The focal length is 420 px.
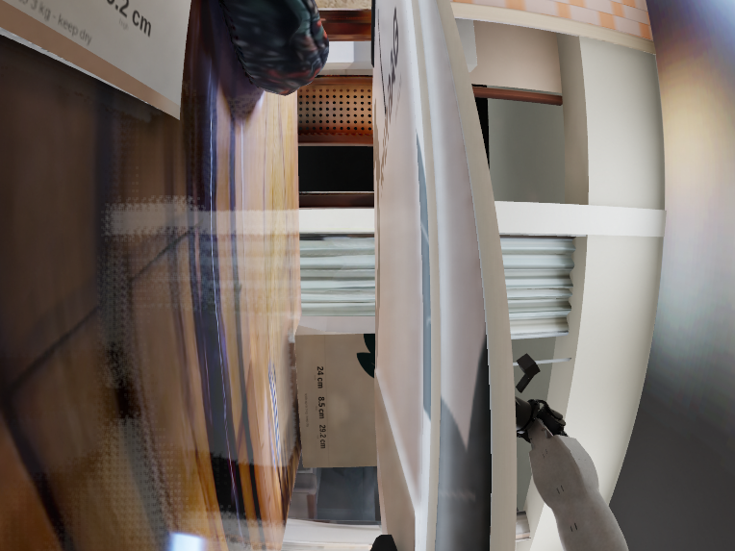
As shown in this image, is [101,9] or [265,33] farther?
[265,33]

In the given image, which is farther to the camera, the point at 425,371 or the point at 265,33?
the point at 265,33

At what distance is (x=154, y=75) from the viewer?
0.156 meters

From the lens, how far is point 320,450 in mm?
624

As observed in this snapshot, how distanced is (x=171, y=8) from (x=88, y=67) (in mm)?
81

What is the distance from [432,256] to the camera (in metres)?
0.061

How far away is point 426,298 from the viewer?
66 mm

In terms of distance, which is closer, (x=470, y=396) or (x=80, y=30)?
(x=470, y=396)

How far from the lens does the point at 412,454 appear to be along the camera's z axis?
0.206 ft

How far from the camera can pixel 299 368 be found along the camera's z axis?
58.5 centimetres

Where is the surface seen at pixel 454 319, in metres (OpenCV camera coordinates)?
(0.011, 0.005, 0.050)

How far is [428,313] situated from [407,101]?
0.119 feet

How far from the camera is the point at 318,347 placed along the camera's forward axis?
1.901ft

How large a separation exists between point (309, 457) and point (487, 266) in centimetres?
66.1

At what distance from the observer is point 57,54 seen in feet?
0.293

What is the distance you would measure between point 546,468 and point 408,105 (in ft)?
2.444

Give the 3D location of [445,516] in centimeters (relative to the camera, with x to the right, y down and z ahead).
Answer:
(1.1, 3.2, 4.8)
